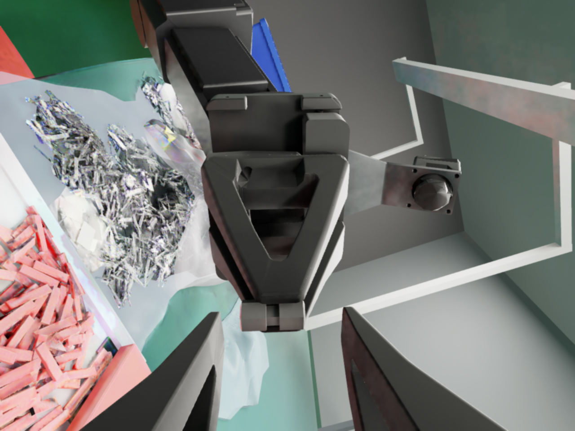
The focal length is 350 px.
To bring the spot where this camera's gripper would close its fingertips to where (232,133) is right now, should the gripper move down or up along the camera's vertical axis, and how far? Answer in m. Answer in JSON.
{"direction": "up", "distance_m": 0.075}

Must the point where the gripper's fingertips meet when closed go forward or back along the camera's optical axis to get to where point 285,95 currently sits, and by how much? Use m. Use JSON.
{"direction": "forward", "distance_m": 0.063}

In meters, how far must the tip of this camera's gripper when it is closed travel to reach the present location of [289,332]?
0.995

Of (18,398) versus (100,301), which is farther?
(100,301)

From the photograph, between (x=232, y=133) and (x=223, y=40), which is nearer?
(x=232, y=133)

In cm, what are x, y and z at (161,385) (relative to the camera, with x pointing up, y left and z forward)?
(-3.2, 2.4, 6.7)

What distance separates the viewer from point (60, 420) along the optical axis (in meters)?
0.248

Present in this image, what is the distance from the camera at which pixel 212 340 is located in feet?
0.301

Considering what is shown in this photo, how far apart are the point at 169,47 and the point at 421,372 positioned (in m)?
0.362

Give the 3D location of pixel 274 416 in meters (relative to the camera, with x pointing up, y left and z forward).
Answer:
(-0.400, 0.026, 0.699)

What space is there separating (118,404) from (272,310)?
0.053 meters

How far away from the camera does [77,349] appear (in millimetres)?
278

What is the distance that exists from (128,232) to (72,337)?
17.4 cm

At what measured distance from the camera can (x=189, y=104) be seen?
0.322 meters

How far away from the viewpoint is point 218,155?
0.164 metres

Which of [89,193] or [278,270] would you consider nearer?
[278,270]

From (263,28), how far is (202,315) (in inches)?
54.54

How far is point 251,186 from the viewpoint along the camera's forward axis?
0.155 metres

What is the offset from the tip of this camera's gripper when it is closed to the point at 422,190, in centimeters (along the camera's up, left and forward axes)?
(4.7, -7.3, 7.8)

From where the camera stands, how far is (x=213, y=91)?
11.98 inches

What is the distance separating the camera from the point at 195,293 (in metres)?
0.552

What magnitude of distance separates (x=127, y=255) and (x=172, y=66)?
0.689ft

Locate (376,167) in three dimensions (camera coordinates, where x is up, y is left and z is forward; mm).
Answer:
(27, -50, 197)

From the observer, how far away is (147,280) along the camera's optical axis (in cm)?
43.2

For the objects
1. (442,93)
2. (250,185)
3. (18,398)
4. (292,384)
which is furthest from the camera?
(442,93)

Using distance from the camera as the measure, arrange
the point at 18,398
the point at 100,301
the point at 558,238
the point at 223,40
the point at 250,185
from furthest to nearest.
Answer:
the point at 558,238 > the point at 223,40 > the point at 100,301 > the point at 18,398 > the point at 250,185

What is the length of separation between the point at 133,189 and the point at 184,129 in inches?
12.45
